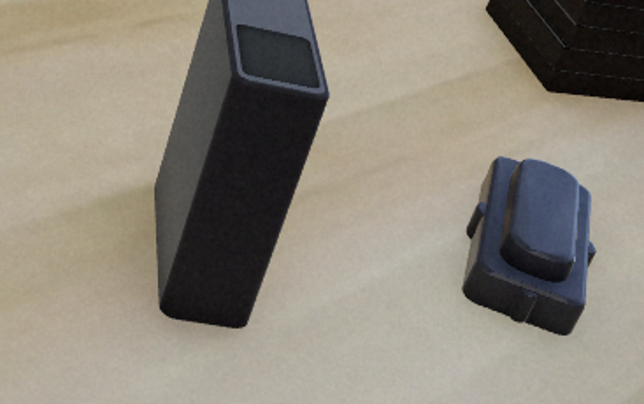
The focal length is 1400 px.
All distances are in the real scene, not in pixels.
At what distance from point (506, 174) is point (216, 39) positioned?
0.639 ft

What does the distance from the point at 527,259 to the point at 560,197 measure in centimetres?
5.4

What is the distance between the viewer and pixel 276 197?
481mm

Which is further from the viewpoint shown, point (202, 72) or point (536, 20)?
point (536, 20)

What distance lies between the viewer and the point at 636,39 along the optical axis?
75.4 cm

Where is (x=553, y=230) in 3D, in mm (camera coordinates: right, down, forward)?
(97, 12, 591)

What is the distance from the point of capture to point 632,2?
73.7 centimetres

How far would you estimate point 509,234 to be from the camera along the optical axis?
0.580 m

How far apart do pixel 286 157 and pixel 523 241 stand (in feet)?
0.476

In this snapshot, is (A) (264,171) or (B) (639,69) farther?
(B) (639,69)

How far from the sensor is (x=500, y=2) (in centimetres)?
80.7

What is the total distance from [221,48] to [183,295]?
0.090 m

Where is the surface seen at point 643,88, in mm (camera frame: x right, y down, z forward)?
(178, -63, 778)

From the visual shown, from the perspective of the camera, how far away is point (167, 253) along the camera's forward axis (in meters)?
0.512

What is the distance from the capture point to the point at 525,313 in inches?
22.48

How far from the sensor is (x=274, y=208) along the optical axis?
483mm

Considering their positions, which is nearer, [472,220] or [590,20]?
[472,220]
